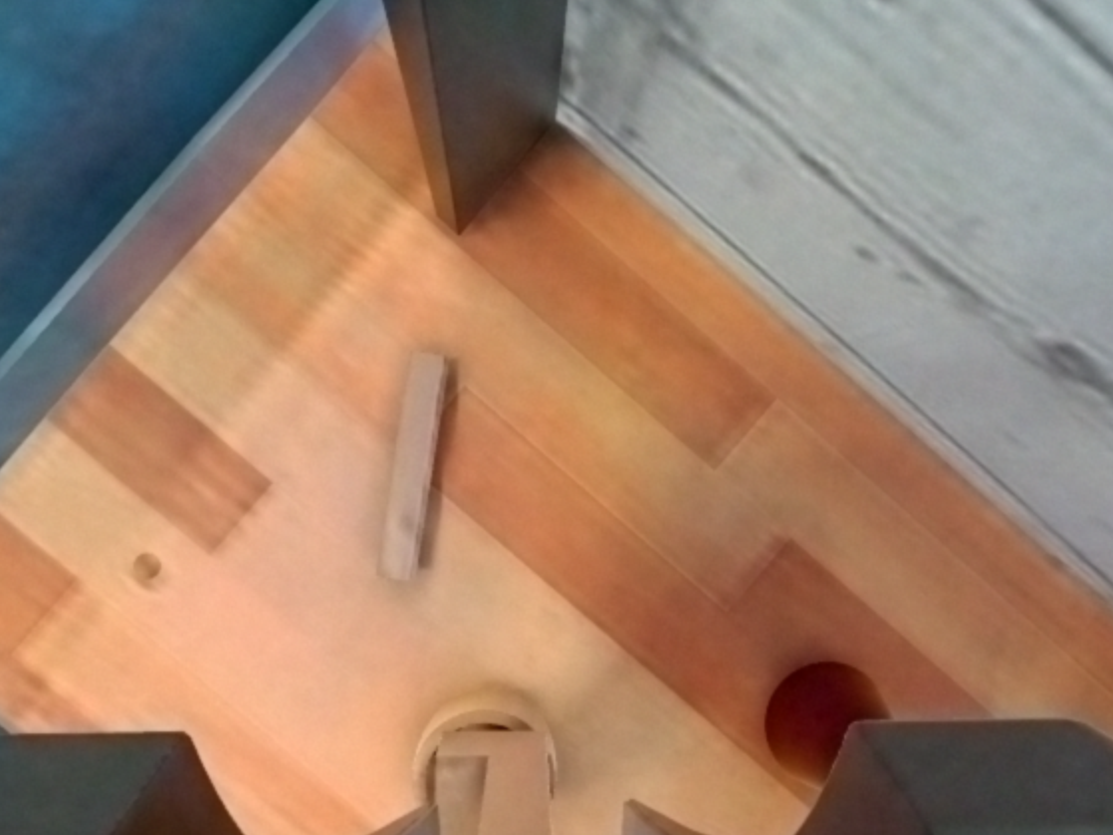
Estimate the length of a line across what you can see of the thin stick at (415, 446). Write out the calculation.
Actual size ≈ 6.6 cm
Endpoints: (395, 579), (430, 352)
Size in the image = √((430 − 395)² + (579 − 352)²) = 230 px
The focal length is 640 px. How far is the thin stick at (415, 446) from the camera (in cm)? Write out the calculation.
Distance = focal length × actual size / size in the image = 640 × 6.6 / 230 = 18.4 cm
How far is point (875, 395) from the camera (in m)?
0.20
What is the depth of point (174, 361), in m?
0.19
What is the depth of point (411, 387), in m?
0.18
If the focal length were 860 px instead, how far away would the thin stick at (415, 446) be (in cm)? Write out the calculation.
Distance = focal length × actual size / size in the image = 860 × 6.6 / 230 = 24.7 cm
